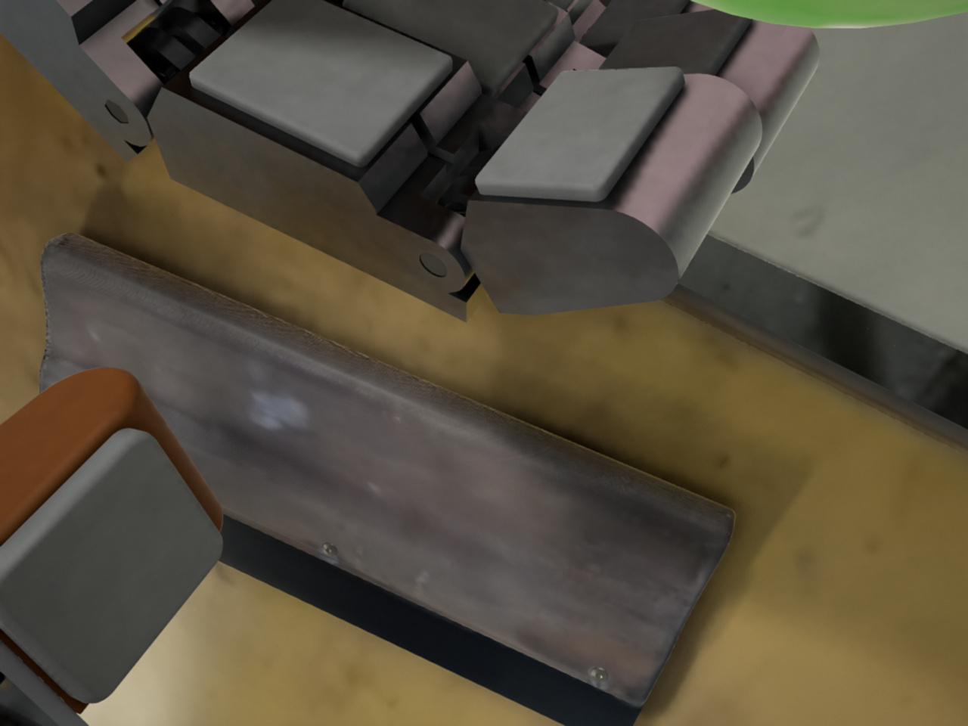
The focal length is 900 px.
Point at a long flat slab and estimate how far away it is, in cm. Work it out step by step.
Pixel: (585, 602)
Opposite edges: (41, 362), (681, 630)
Size in pixels = sqrt((681 - 41)**2 + (630 - 362)**2) = 694 px
Actual size ~ 28.1 cm
Distance = focal length * actual size / size in pixels = 900 * 28.1 / 694 = 36.4 cm
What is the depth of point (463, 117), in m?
0.146
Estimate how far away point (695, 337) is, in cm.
30.2
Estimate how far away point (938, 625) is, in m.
0.318
